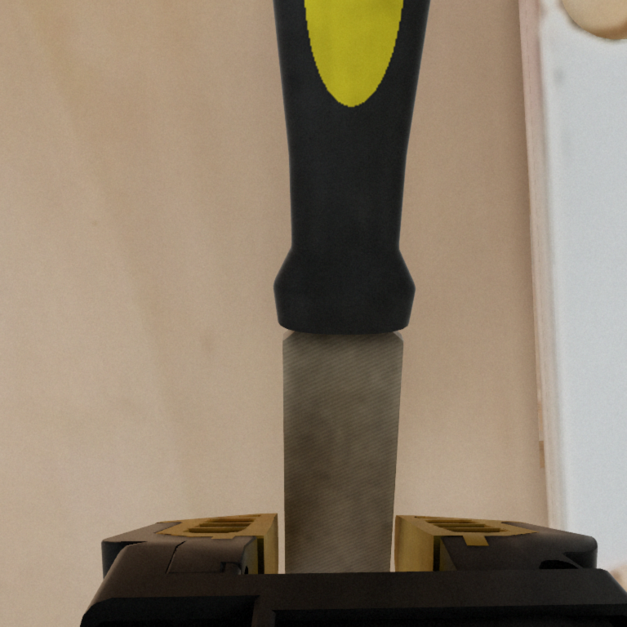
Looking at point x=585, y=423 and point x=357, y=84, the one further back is point x=585, y=423.
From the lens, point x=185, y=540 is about 10.2 cm away.
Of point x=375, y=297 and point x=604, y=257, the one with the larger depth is point x=604, y=257.
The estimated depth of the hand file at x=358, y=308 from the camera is 12.7 cm.
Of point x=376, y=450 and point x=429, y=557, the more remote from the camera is point x=376, y=450.
